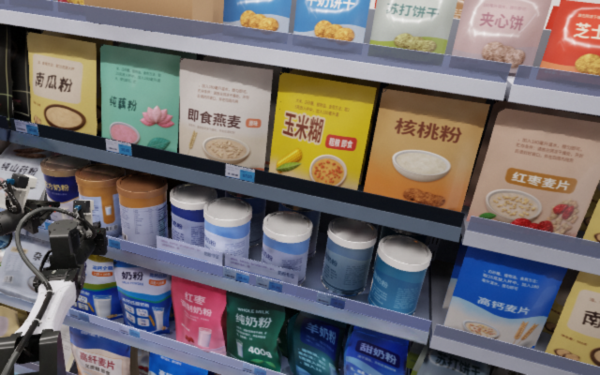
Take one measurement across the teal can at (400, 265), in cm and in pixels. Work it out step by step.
True size ≈ 18.9 cm
Opposite edges: (389, 309), (408, 237)
Size in the image = √((408 - 389)² + (309 - 237)²) = 74 px
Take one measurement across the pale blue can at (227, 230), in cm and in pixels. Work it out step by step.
True size ≈ 16.1 cm
Opposite edges: (227, 196), (227, 252)
Size in the image = 252 - 196 = 56 px
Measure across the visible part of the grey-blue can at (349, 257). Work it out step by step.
True size ≈ 11.9 cm
Opposite edges: (325, 252), (370, 262)
Size in the image = √((370 - 325)² + (262 - 252)²) = 46 px
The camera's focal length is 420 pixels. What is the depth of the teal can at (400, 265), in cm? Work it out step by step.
Distance from the camera = focal length × true size / size in the image = 420 × 18.9 / 74 = 107.3 cm
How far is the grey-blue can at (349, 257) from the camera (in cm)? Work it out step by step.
Distance from the camera = focal length × true size / size in the image = 420 × 11.9 / 46 = 108.7 cm
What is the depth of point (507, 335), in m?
0.983
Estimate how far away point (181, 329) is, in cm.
128.5
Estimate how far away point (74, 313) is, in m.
1.360
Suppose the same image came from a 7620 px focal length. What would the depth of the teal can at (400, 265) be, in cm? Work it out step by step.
Distance from the camera = focal length × true size / size in the image = 7620 × 18.9 / 74 = 1946.2 cm
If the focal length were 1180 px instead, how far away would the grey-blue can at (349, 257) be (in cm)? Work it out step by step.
Distance from the camera = focal length × true size / size in the image = 1180 × 11.9 / 46 = 305.3 cm
